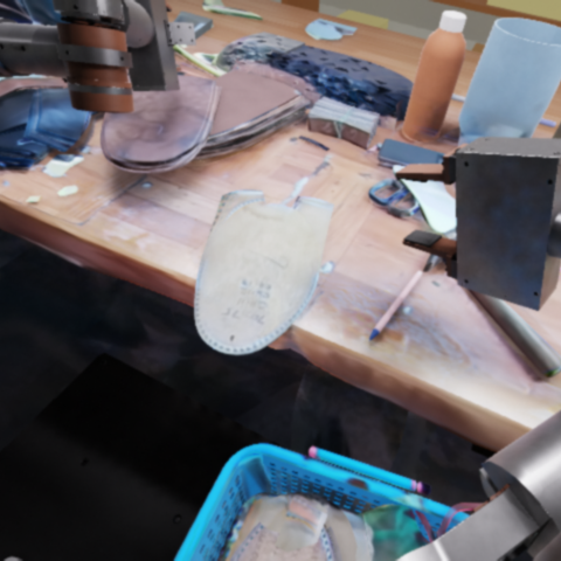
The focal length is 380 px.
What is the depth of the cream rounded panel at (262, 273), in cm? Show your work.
Physical span ≈ 15.4 cm
Endpoints: (201, 261), (316, 285)
Apparent span = √((316 − 201)² + (285 − 261)²) = 117 px
Depth = focal length × physical span / apparent span = 380 × 15.4 / 117 = 50.0 cm
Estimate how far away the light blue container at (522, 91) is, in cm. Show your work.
Physical span ≈ 13.1 cm
Endpoints: (474, 72), (549, 102)
Apparent span = √((549 − 474)² + (102 − 72)²) = 81 px
Depth = focal length × physical span / apparent span = 380 × 13.1 / 81 = 61.5 cm
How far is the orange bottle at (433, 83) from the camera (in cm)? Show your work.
Physical span ≈ 7.3 cm
Endpoints: (415, 78), (453, 90)
Apparent span = √((453 − 415)² + (90 − 78)²) = 40 px
Depth = focal length × physical span / apparent span = 380 × 7.3 / 40 = 69.3 cm
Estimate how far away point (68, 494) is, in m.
0.626
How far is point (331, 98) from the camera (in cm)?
78.5
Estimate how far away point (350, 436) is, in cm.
83.9
